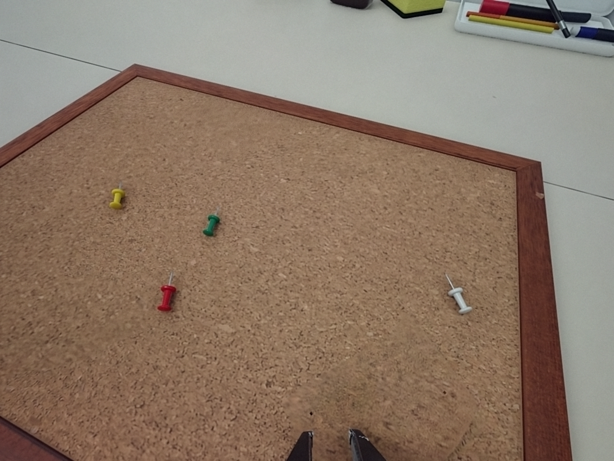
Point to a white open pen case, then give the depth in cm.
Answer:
(481,30), 40.8 cm

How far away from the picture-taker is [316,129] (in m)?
0.261

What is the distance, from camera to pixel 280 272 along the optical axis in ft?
0.583

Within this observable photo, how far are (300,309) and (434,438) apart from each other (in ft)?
0.271

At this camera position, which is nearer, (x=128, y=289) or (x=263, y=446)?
(x=263, y=446)

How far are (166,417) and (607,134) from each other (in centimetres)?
41.9

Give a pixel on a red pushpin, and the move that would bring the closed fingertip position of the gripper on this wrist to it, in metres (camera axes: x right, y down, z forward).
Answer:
(168, 289), offset (-0.084, -0.043, 0.053)

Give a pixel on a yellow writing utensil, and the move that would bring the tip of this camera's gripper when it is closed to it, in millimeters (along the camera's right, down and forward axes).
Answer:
(503, 22), offset (260, -359, 301)

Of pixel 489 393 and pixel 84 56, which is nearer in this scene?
pixel 489 393

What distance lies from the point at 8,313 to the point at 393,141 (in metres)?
0.276

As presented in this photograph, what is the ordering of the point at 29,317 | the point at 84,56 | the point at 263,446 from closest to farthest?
1. the point at 263,446
2. the point at 29,317
3. the point at 84,56

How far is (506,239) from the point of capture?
0.195m

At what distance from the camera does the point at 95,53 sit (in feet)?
1.197

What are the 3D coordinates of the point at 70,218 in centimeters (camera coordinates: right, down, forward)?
(-15.6, -0.8, 19.8)

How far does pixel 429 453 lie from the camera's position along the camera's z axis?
5.02 inches

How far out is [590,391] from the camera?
15.6 centimetres

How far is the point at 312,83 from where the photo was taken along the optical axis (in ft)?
1.091

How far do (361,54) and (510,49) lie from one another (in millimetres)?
198

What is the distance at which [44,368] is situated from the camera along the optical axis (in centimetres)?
14.4

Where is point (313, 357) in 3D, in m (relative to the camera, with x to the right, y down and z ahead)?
(0.003, 0.063, 0.150)
